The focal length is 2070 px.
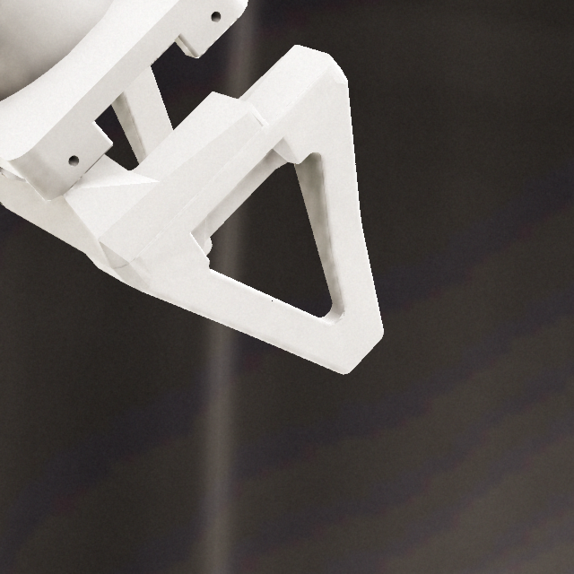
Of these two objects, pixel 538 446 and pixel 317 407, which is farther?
pixel 538 446

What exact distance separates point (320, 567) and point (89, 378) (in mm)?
282

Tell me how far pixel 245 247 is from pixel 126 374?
0.141 metres

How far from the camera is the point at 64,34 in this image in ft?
1.519

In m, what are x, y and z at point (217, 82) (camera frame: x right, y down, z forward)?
(-0.053, -0.155, 1.573)

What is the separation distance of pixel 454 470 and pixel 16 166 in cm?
136.4

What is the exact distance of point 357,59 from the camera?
1635mm

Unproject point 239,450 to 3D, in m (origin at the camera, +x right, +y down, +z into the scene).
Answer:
(-0.039, 0.135, 1.702)

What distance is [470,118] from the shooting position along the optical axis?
170.3cm

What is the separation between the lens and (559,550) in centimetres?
187.7

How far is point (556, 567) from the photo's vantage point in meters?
1.881

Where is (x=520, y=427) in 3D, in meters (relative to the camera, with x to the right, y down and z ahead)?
(0.206, 0.124, 1.829)

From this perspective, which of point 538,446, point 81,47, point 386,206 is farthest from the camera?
point 538,446

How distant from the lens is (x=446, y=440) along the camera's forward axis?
176.6cm

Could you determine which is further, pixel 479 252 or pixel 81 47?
pixel 479 252

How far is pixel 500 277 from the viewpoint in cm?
177.4

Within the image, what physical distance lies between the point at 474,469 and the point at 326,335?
132.7cm

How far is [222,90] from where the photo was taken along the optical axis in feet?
5.182

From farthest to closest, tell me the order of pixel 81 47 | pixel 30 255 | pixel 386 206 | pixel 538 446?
1. pixel 538 446
2. pixel 386 206
3. pixel 30 255
4. pixel 81 47

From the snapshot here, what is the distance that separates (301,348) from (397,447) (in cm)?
125.6

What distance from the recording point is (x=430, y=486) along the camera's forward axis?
5.789ft

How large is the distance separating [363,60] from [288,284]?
0.629 ft
